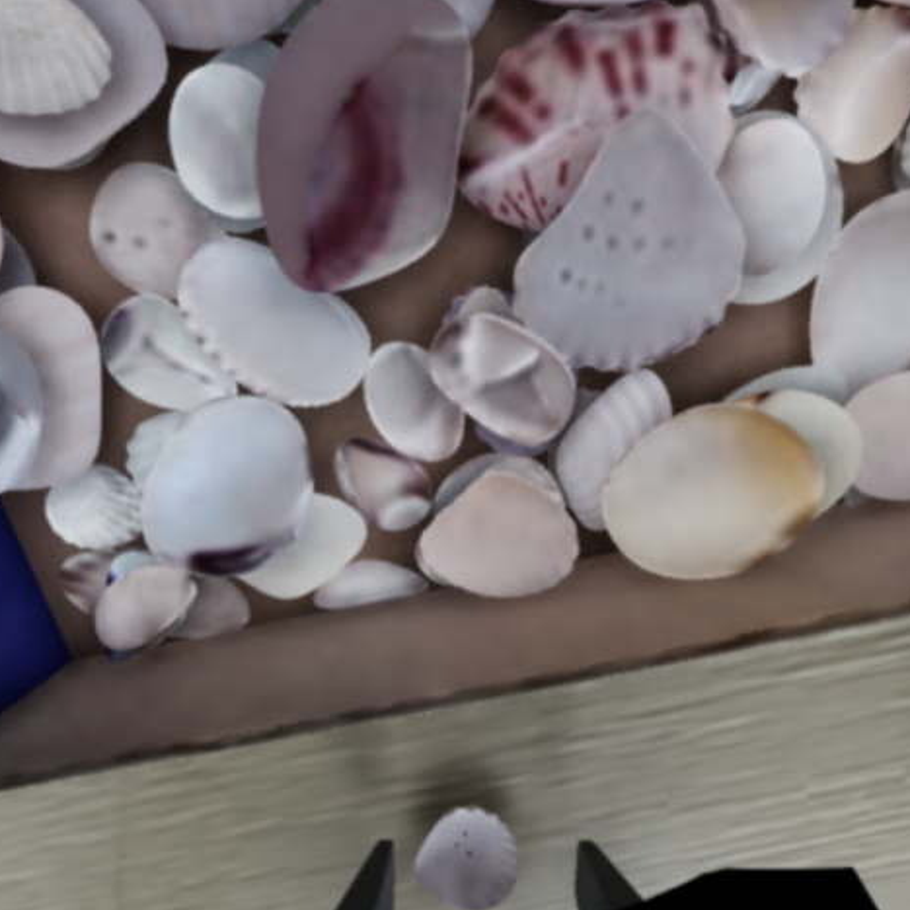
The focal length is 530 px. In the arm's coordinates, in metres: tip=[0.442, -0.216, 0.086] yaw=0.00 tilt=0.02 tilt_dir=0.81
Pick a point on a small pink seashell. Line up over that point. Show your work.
Small pink seashell: pixel (474, 854)
Where the gripper would land: (482, 830)
Gap right in the image ≈ -0.001 m
Gap up in the image ≈ -0.008 m
Image right, in the arm's axes = (cos(yaw), sin(yaw)) = (cos(0.00), sin(0.00)) = (1.000, 0.000)
Image up, in the arm's axes = (-sin(yaw), cos(yaw)) = (0.000, 1.000)
Move = gap right * image right + gap up * image up = -0.001 * (1.000, 0.000) + (-0.008) * (0.000, 1.000) = (-0.001, -0.008) m
Target = tip + move = (0.442, -0.216) + (-0.001, -0.008) = (0.441, -0.224) m
Distance to move = sqrt((-0.001)^2 + (-0.008)^2) = 0.008 m
Lined up already (within 0.02 m)? 0.008 < 0.02, so yes
